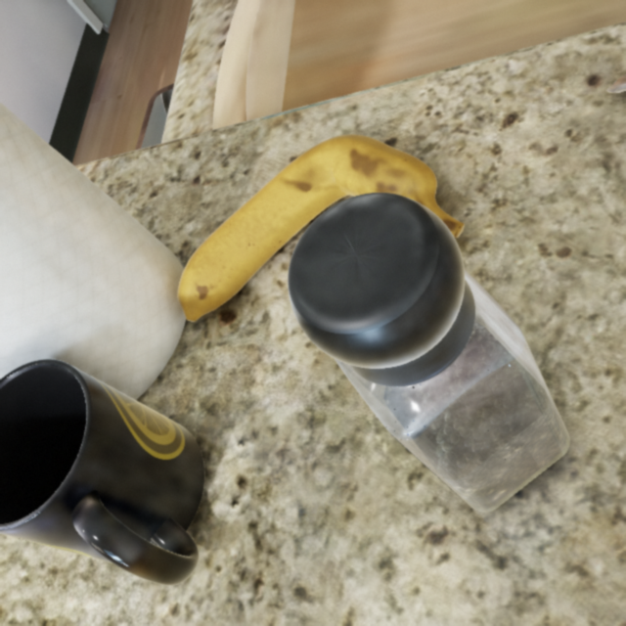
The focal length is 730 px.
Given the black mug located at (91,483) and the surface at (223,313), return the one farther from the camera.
The surface at (223,313)
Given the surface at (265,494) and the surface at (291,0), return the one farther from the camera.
The surface at (291,0)
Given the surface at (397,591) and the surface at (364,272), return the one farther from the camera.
The surface at (397,591)
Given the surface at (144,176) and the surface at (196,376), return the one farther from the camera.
The surface at (144,176)
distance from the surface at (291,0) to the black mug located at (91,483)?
53.9 cm
